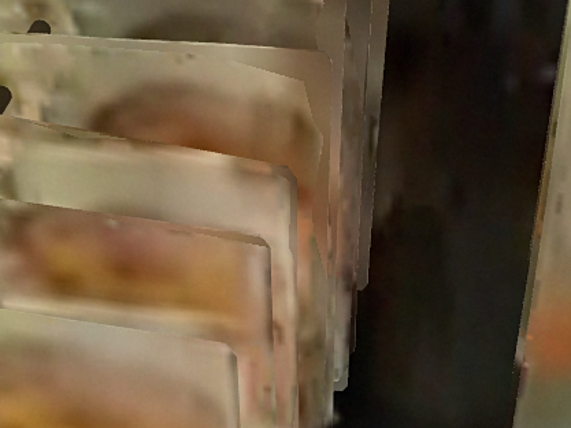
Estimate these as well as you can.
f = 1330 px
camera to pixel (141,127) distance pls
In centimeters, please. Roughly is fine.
Depth: 34 centimeters.
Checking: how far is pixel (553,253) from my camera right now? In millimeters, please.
393 millimeters.
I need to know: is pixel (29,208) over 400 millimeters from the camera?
no
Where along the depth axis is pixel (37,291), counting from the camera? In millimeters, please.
Depth: 292 millimeters.
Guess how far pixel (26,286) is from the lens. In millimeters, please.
I'd estimate 292 millimeters.
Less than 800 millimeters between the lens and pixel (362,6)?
yes
